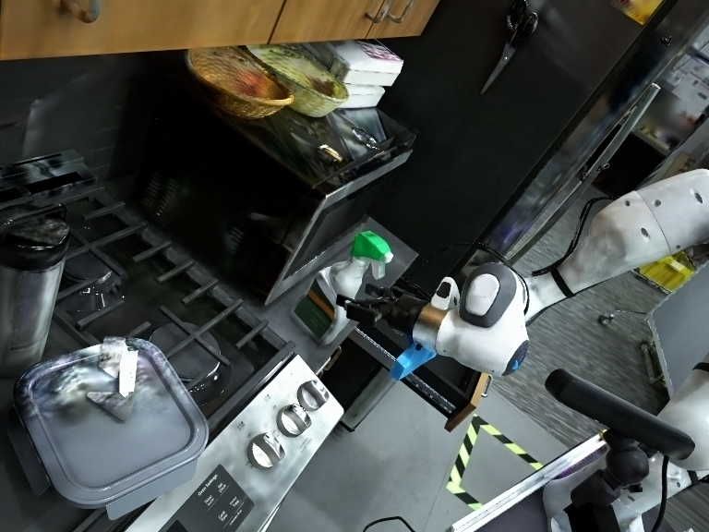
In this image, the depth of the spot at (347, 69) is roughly 114.8 centimeters.
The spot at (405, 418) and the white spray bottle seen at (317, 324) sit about 135.7 centimeters from each other.
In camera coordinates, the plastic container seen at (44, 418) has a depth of 59.3 centimeters.
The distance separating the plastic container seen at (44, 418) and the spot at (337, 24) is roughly 72.6 centimeters.
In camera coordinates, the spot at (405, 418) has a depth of 228.7 centimeters.
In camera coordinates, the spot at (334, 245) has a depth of 125.0 centimeters.
